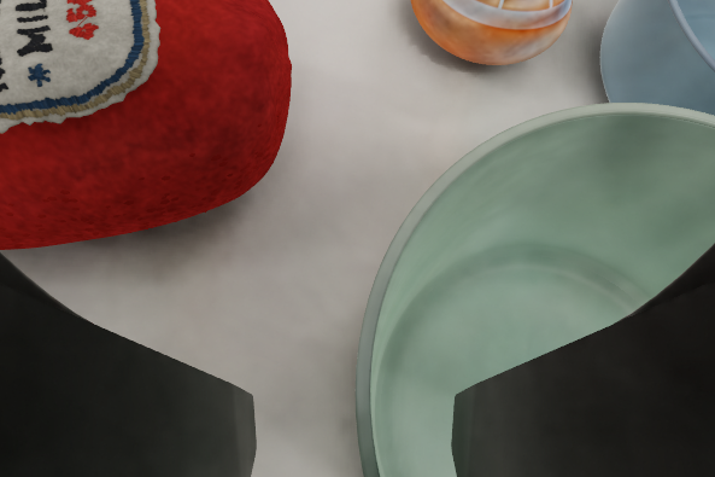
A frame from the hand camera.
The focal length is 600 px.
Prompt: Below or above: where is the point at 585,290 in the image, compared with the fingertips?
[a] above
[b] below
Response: [a] above

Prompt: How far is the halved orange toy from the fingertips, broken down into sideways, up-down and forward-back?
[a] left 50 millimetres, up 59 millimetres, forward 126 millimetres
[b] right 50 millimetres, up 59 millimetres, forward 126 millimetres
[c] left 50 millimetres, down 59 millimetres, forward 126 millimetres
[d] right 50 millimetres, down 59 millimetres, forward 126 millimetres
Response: [b] right 50 millimetres, up 59 millimetres, forward 126 millimetres

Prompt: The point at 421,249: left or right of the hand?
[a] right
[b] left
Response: [a] right

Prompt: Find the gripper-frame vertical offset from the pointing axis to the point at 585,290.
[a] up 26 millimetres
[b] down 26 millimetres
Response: [b] down 26 millimetres

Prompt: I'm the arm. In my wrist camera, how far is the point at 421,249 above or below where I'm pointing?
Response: Up 9 millimetres

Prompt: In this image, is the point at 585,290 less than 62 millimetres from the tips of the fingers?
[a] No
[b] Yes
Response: [a] No

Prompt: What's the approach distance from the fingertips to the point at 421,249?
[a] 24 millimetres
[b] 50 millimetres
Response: [b] 50 millimetres

